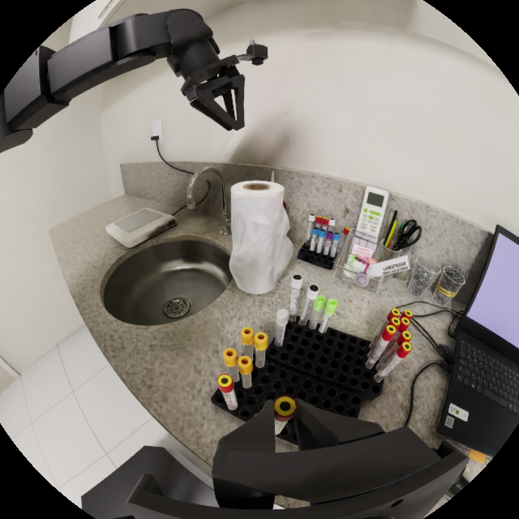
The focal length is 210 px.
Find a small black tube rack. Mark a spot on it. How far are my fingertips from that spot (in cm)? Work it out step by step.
Where the fingertips would meet: at (282, 406), depth ≈ 11.8 cm
Small black tube rack: at (326, 259), depth ≈ 48.8 cm
Ahead = object depth - fingertip depth = 48.8 - 11.8 = 37.0 cm
Right of the fingertips ≈ 14.4 cm
Down from the fingertips ≈ -10.0 cm
Distance = sqrt(ahead^2 + right^2 + down^2) = sqrt(37.0^2 + 14.4^2 + (-10.0)^2) = 40.9 cm
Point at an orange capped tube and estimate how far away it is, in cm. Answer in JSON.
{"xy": [262, 342], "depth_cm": 22.6}
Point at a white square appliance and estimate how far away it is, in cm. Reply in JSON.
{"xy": [128, 227], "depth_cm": 60.5}
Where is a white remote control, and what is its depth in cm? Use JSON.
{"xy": [377, 202], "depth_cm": 40.0}
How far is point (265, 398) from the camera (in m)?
0.227
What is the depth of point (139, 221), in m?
0.639
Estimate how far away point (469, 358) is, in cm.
23.0
